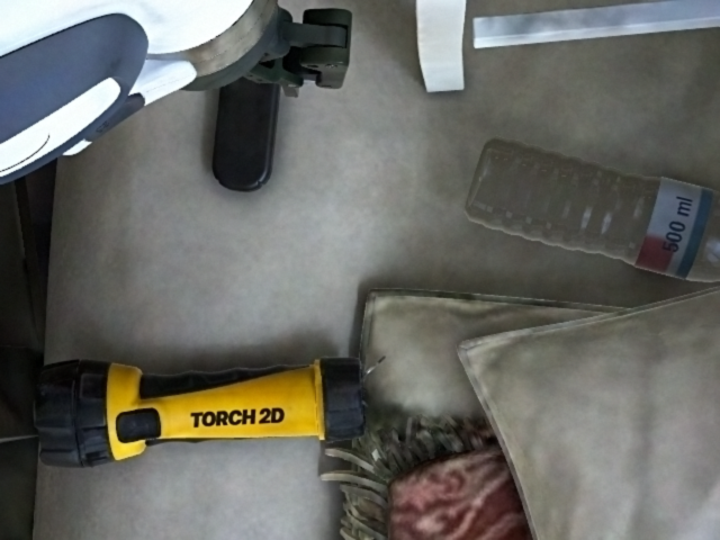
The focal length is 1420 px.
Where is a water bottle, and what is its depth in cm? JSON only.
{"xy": [583, 196], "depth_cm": 90.3}
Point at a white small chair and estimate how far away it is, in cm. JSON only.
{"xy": [649, 12], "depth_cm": 82.6}
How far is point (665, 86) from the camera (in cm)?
95.9
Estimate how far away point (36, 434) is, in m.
1.257
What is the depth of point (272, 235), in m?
0.924
